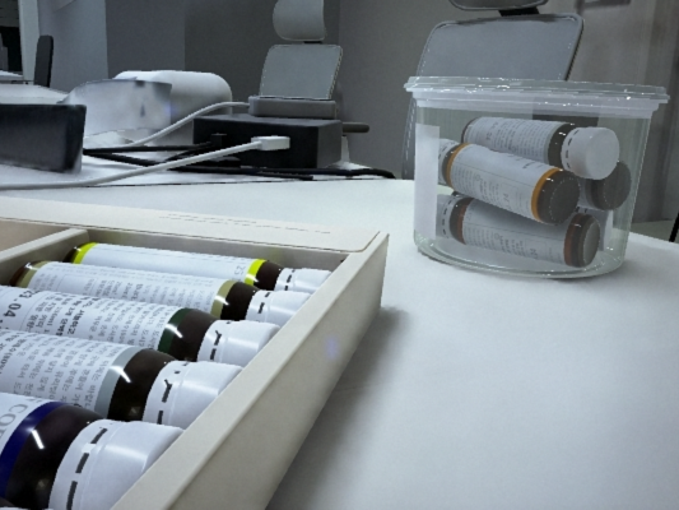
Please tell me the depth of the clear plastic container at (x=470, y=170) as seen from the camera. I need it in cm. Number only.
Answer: 28.5
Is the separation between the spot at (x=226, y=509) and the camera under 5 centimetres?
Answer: no
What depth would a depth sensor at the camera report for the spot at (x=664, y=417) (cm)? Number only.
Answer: 16.8
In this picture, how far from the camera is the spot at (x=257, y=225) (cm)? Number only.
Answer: 23.4
